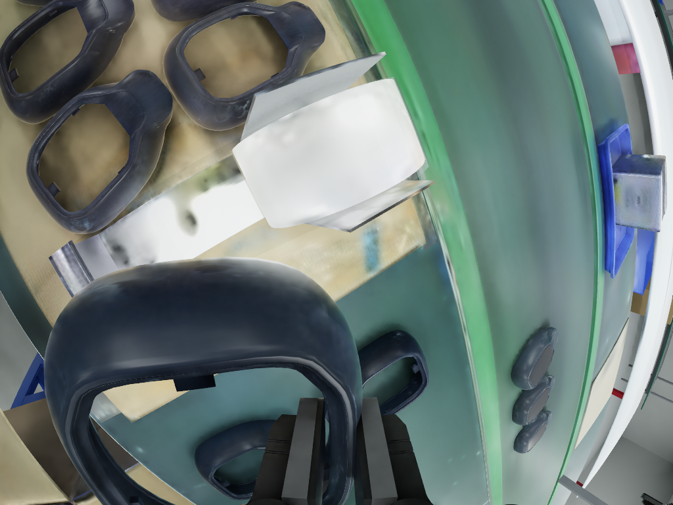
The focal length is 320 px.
Along the camera's viewing axis, the dark navy housing at x=129, y=344 is 4.7 cm out.
In camera coordinates, the dark ring housing at x=146, y=109 has a depth of 16.5 cm.
The offset in depth of point x=539, y=293 relative to point x=62, y=296 is 25.9 cm.
The depth at point x=209, y=441 is 24.5 cm.
